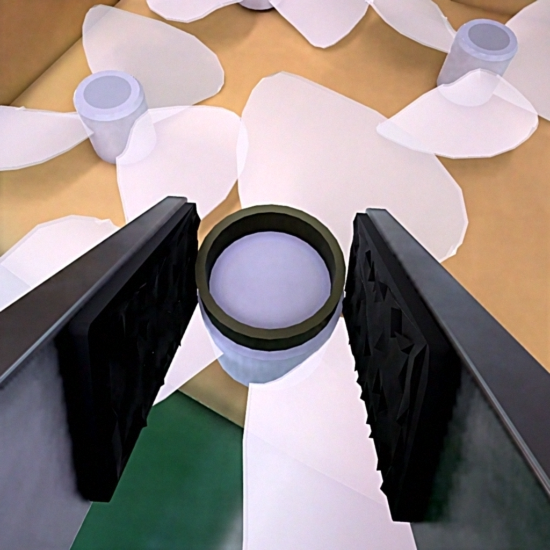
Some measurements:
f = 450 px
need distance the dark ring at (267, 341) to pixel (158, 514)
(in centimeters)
11.6 centimeters
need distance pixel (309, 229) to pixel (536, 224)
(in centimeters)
16.7 centimeters
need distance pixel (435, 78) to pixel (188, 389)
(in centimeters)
21.5 centimeters
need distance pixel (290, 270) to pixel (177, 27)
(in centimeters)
23.4 centimeters
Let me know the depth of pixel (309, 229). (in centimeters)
9.2 centimeters
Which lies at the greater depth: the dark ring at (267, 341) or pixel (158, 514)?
pixel (158, 514)
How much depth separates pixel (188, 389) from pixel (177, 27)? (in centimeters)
9.7 centimeters
